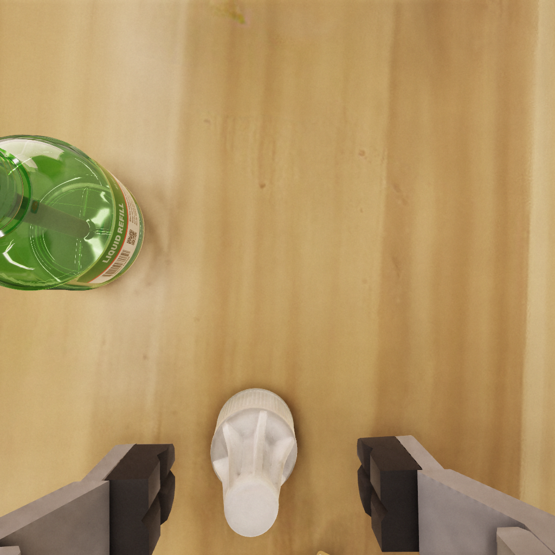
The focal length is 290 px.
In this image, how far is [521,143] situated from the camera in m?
0.119

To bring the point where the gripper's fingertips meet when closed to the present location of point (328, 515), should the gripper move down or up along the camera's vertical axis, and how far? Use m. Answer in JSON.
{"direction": "down", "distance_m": 0.037}

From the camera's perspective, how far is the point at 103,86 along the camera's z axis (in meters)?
0.114

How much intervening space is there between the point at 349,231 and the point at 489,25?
105mm

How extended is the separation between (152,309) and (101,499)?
0.061 metres

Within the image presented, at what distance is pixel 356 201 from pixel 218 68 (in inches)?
3.00

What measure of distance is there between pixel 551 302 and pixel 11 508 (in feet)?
0.716

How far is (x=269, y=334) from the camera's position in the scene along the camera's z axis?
112mm

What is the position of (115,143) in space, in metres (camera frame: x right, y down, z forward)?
(-0.063, -0.052, 0.113)

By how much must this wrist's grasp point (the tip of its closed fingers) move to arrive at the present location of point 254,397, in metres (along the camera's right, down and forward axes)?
(-0.005, -0.010, 0.020)

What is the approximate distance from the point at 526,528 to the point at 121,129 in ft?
0.510

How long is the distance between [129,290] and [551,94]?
0.188 m

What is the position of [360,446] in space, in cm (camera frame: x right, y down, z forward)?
(2.2, 4.5, 7.8)

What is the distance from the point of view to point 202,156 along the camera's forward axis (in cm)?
11.4

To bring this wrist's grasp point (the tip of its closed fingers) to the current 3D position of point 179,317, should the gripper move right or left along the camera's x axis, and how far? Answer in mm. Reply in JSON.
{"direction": "left", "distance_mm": 34}

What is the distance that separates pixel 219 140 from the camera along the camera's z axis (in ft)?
0.375

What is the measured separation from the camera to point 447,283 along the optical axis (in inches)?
4.54

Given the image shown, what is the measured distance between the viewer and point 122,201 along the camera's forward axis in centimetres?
9.2

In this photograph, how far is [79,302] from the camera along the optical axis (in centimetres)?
11.0

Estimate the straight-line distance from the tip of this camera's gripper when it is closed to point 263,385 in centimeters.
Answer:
3.1

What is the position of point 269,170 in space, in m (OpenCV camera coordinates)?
(-0.003, -0.042, 0.115)

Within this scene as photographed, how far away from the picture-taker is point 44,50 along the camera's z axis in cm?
11.3
